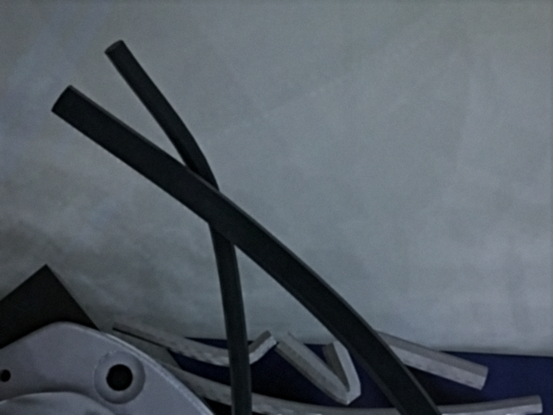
| depth to pixel [416, 195] (cm) | 46.0 |
| depth to pixel [356, 167] (cm) | 46.3 |
| depth to pixel [283, 383] (cm) | 44.2 |
| depth to pixel [366, 413] (cm) | 41.2 |
| depth to pixel [466, 255] (cm) | 45.6 |
| depth to pixel [359, 166] (cm) | 46.3 |
| pixel [223, 114]–pixel [466, 255] distance (cm) | 10.7 |
| point-to-point distance pixel [356, 167]–pixel [283, 383] (cm) | 8.7 |
